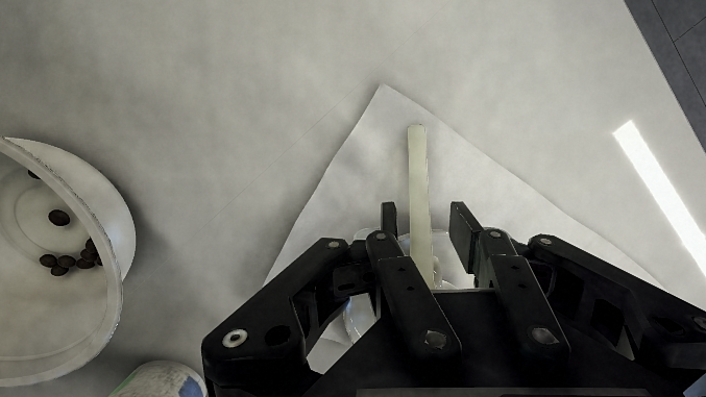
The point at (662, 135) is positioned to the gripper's right.
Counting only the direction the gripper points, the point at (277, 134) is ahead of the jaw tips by 4cm.
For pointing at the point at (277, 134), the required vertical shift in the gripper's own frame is up.
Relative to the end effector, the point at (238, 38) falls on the left.
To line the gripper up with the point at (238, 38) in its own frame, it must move 10cm up.
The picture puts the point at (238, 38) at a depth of 17cm.
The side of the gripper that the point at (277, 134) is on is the left.
